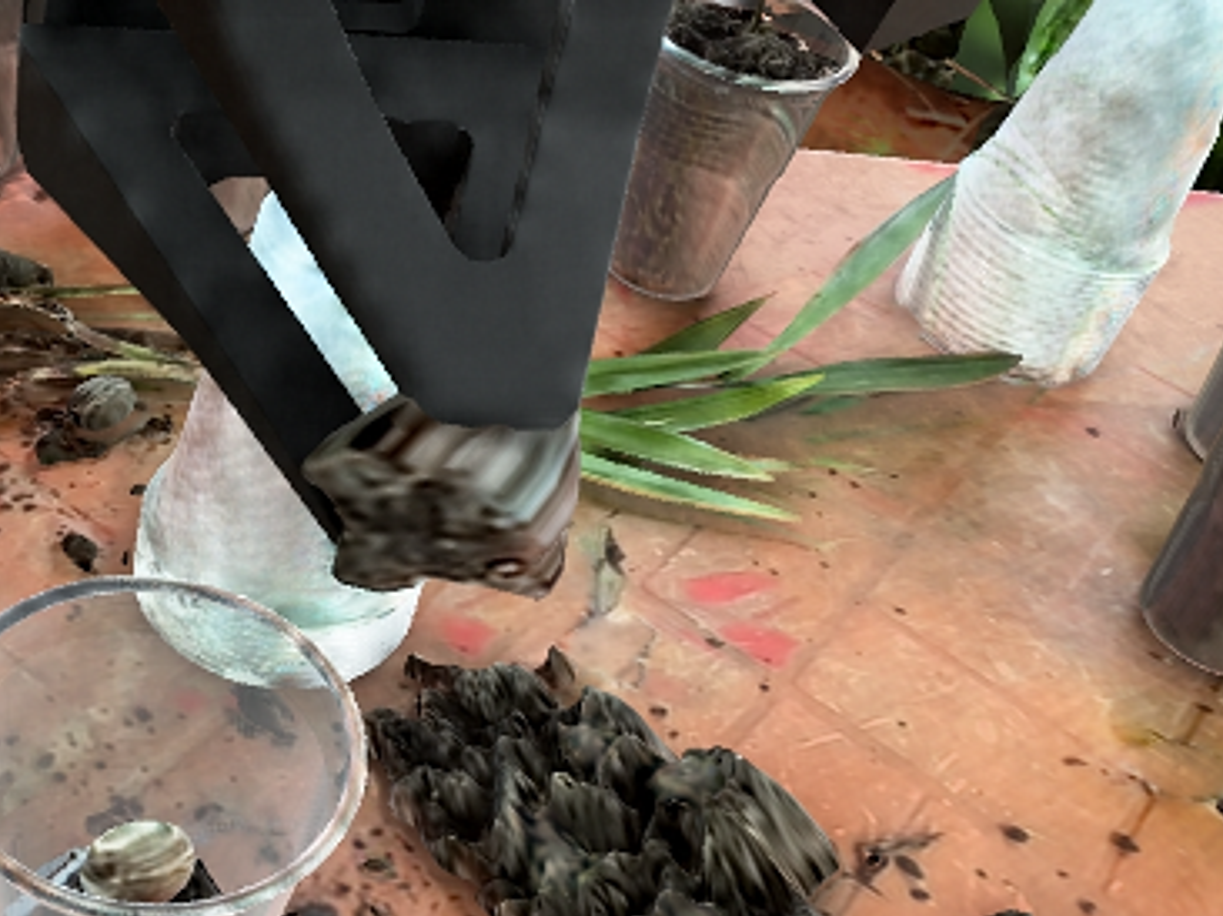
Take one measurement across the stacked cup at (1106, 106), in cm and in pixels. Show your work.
Actual size: about 5.8 cm
Edges: (1037, 77), (1209, 151)
Size in pixels = sqrt((1209 - 1037)^2 + (151 - 77)^2) = 187 px
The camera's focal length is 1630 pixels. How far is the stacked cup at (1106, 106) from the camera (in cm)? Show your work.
Distance = focal length * actual size / size in pixels = 1630 * 5.8 / 187 = 50.6 cm
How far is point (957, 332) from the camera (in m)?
0.56
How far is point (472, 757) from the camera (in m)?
0.39
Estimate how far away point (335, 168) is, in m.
0.15
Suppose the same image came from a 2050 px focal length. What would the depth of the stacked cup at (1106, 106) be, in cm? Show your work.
Distance = focal length * actual size / size in pixels = 2050 * 5.8 / 187 = 63.6 cm
